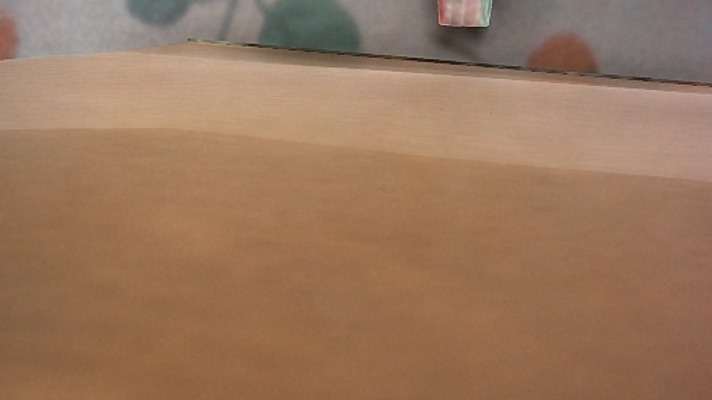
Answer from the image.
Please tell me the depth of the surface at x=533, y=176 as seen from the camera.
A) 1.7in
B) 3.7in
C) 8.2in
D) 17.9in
B
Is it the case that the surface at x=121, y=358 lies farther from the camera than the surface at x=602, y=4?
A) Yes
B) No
B
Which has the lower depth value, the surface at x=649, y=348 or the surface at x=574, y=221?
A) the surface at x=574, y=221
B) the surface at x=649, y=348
B
